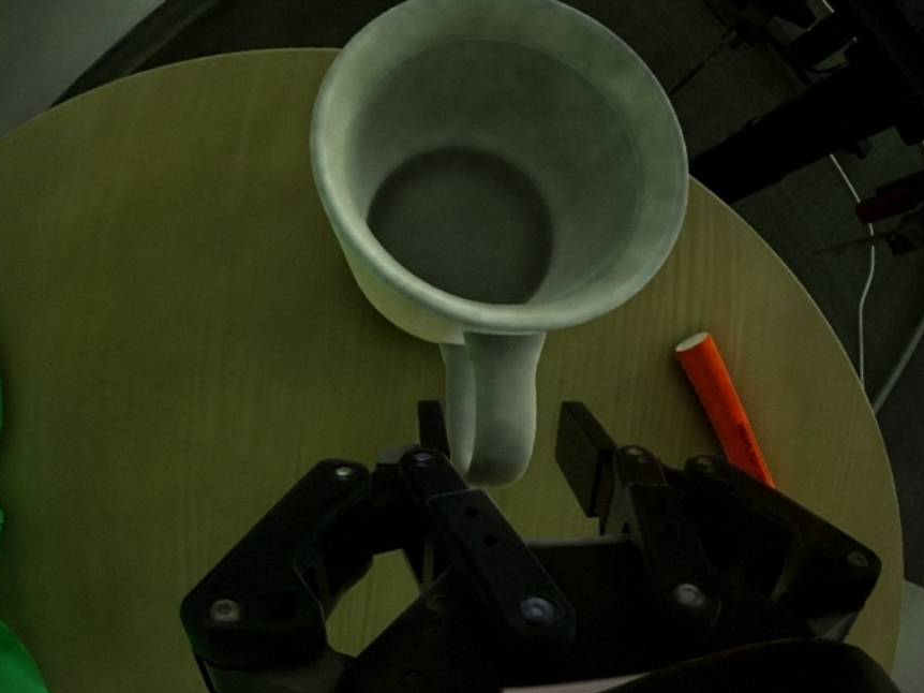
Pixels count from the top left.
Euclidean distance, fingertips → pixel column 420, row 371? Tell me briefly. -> 5.8 cm in a straight line.
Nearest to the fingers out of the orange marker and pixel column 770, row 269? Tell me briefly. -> The answer is the orange marker.
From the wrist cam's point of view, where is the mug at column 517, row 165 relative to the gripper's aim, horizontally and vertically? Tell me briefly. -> Approximately 1.4 cm right and 8.4 cm up.
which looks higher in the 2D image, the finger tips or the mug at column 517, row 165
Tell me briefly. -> In the 2D image, the mug at column 517, row 165 appears higher than the finger tips.
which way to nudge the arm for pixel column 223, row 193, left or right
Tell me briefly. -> I'm going with left.
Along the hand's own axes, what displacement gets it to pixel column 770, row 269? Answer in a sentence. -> The gripper should go 15.6 cm right, 4.9 cm up and 7.5 cm forward.
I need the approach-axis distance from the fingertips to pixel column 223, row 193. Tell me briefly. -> Approx. 7.8 cm.
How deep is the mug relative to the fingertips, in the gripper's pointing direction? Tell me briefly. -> 5.5 cm or so.
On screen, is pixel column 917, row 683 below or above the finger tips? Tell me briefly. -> In the image, pixel column 917, row 683 is below the finger tips.
